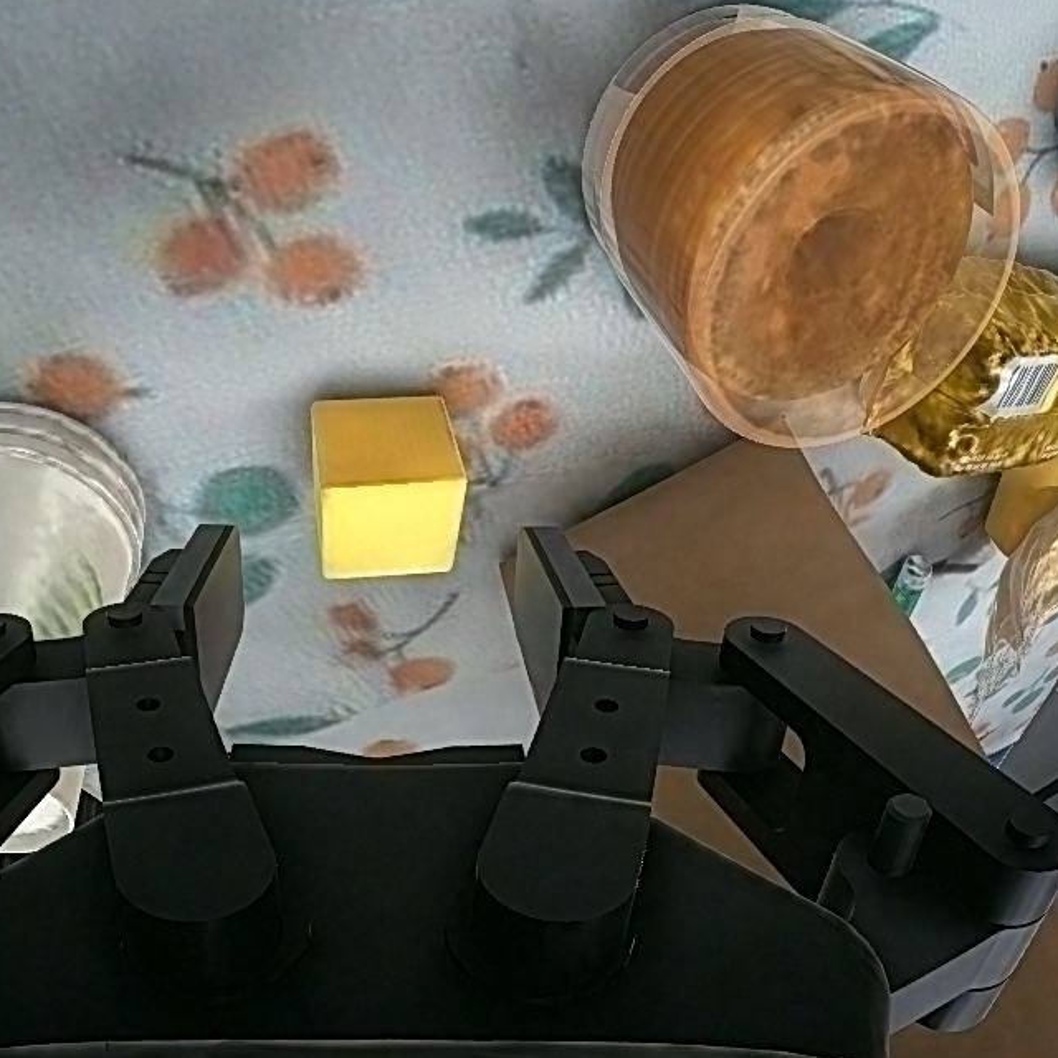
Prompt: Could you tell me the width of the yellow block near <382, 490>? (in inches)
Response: 1.5 in.

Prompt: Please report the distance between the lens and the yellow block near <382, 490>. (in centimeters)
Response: 20.0 cm.

